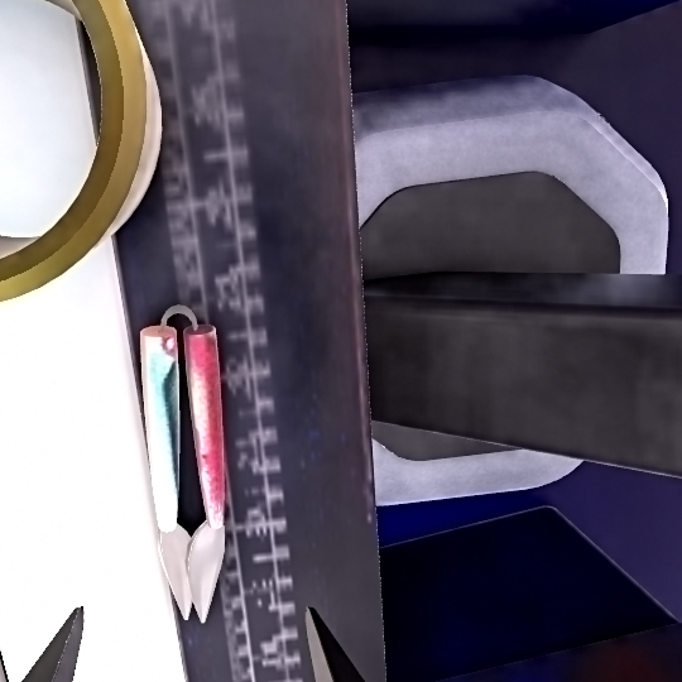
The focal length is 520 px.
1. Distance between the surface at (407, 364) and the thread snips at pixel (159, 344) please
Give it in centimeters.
39.2
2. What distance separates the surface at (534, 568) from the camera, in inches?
38.8
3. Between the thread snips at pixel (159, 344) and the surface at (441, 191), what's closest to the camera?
thread snips at pixel (159, 344)
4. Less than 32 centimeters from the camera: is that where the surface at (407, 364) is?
nope
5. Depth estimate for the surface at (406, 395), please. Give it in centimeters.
52.4
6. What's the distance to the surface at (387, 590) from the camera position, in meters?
0.964
